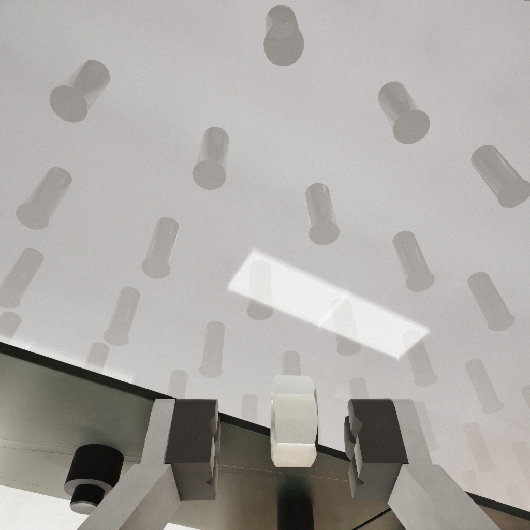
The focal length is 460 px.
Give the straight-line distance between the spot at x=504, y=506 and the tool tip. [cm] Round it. approximately 11 cm
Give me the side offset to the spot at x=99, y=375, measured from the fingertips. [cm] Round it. left by 5 cm
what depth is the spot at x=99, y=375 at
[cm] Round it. approximately 12 cm
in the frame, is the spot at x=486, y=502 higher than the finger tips no
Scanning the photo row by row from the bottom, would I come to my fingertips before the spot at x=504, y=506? no
